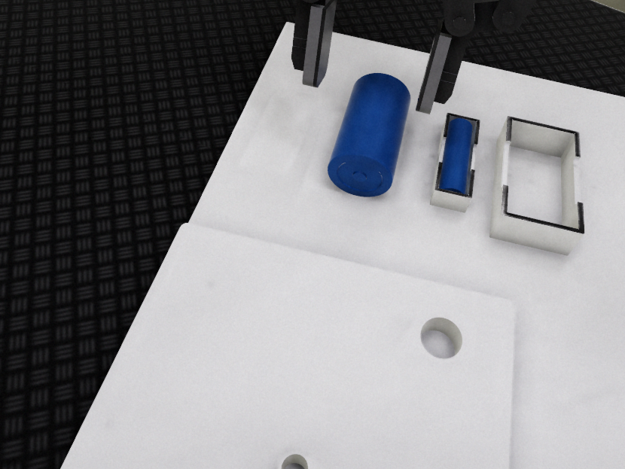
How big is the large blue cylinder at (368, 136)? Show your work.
Actual size ≈ 6.6 cm
Endpoints: (354, 195), (385, 73)
Apparent size = sqrt((385 - 354)^2 + (195 - 73)^2) = 126 px
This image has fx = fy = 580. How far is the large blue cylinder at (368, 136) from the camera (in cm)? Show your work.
Depth = focal length * actual size / apparent size = 580 * 6.6 / 126 = 30.4 cm
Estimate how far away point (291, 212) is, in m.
0.283
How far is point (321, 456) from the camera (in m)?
0.204
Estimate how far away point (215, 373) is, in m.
0.217
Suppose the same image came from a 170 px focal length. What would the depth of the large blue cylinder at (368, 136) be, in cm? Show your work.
Depth = focal length * actual size / apparent size = 170 * 6.6 / 126 = 8.9 cm
